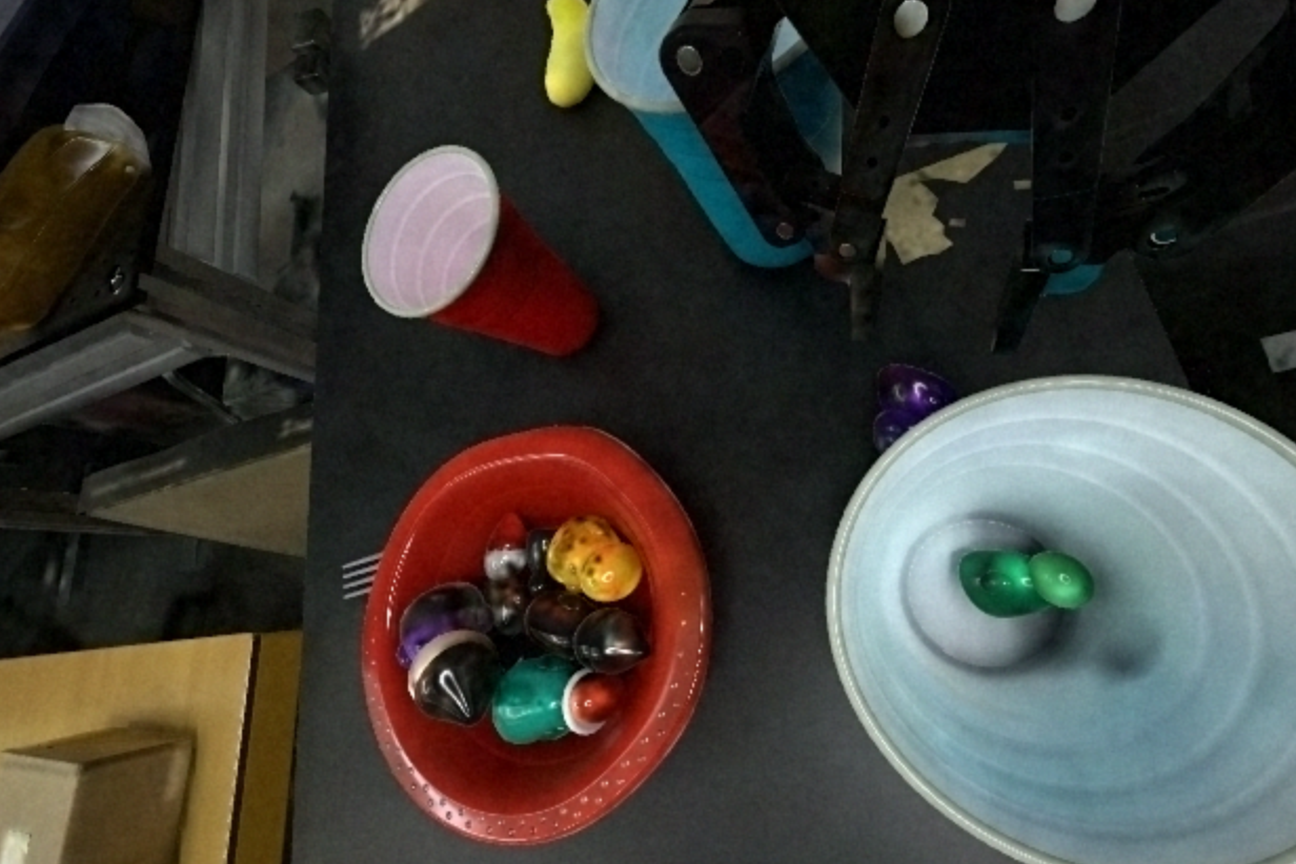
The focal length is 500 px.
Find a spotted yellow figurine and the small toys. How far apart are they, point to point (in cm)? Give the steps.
Spotted yellow figurine: at (615, 564), depth ~ 22.0 cm
Small toys: at (466, 688), depth ~ 20.5 cm
Gap in the image plane ~ 7.6 cm
Depth gap = 22.0 - 20.5 = 1.5 cm
Distance = sqrt(gap in the image plane**2 + depth gap**2) = sqrt(7.6**2 + 1.5**2) = 7.7 cm
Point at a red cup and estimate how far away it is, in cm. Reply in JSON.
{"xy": [451, 270], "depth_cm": 26.1}
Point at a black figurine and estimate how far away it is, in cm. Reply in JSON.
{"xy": [583, 638], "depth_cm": 21.2}
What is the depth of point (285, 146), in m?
0.68
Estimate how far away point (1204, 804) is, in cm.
9.7
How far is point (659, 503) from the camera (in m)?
0.21
